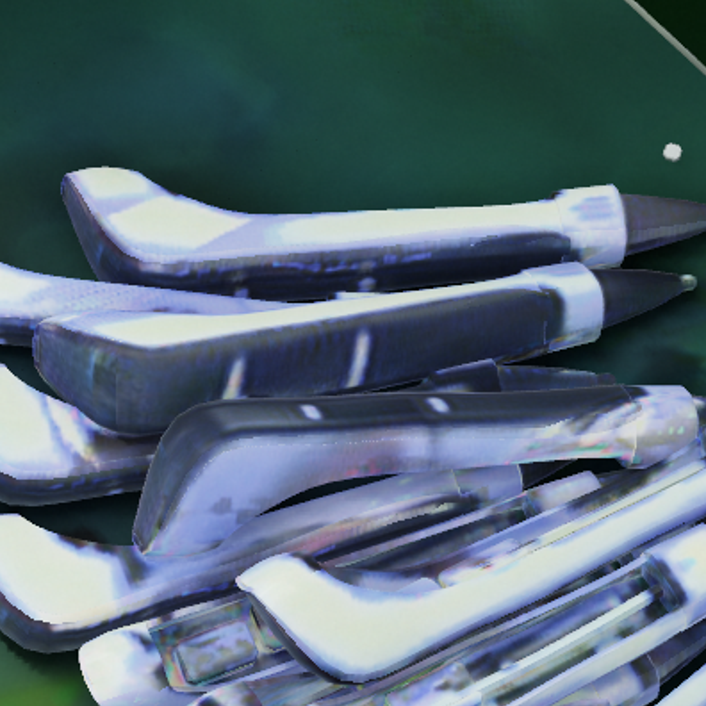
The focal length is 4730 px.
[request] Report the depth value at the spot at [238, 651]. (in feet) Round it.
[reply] 4 ft
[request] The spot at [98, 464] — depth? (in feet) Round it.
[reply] 4 ft
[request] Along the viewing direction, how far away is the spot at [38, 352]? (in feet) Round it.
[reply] 4 ft
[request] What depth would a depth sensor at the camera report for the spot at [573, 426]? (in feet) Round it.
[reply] 4 ft
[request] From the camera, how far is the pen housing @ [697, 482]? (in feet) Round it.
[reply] 4 ft
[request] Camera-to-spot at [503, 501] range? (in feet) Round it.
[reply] 4 ft
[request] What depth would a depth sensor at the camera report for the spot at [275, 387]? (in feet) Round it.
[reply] 4 ft
